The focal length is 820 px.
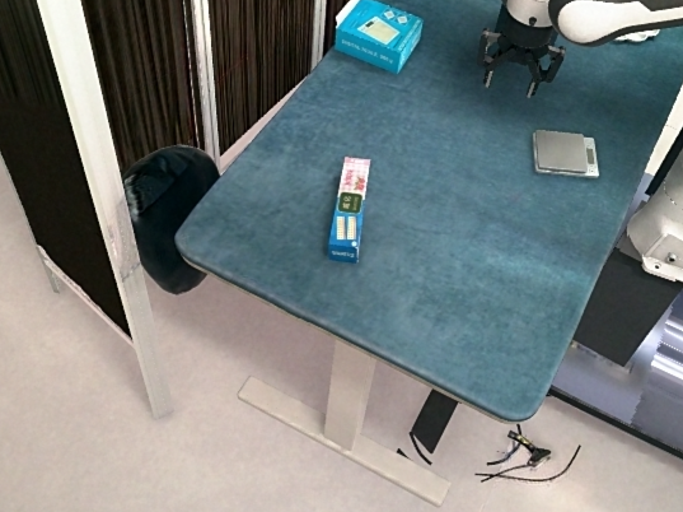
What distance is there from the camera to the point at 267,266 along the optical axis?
148.2cm

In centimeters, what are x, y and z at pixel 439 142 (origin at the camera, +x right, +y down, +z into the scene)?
(20.0, -23.3, 169.0)

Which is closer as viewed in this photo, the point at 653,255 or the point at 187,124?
the point at 653,255

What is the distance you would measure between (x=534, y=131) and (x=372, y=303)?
0.56 meters

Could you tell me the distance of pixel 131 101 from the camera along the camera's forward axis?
1.99 meters

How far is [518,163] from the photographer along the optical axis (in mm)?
1670

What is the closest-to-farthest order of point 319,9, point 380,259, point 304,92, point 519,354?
point 519,354 < point 380,259 < point 304,92 < point 319,9

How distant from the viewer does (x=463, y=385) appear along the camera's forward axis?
53.97 inches

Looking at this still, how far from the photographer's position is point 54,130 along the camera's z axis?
142.5 centimetres

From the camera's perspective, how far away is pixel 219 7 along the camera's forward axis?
197.0 cm

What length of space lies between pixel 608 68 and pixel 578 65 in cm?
6.8

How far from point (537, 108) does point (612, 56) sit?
0.867 ft

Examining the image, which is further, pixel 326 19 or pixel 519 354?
pixel 326 19

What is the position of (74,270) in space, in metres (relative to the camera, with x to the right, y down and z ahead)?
(-0.633, 0.035, 1.929)

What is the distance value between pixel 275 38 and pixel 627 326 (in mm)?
1220

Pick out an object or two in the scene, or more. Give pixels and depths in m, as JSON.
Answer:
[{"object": "blue scale box", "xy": [379, 36], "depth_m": 1.780}, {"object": "digital scale", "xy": [579, 159], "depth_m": 1.660}]

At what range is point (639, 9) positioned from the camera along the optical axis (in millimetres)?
1073

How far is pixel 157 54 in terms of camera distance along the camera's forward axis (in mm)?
1932
